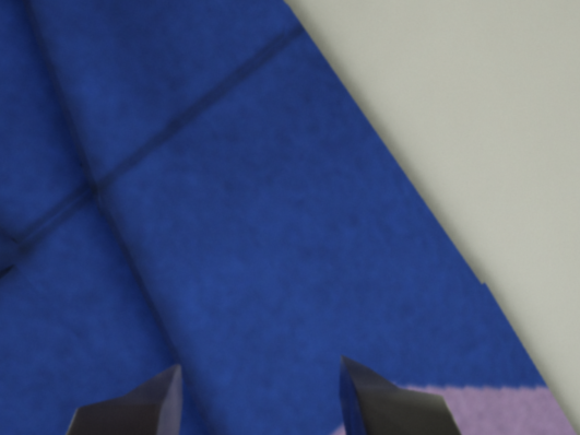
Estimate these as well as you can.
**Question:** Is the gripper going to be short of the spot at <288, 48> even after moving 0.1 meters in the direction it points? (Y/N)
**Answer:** N

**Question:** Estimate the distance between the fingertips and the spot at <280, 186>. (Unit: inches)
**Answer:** 2.3 inches

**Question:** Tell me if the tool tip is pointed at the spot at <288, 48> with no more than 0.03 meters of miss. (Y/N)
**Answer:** N

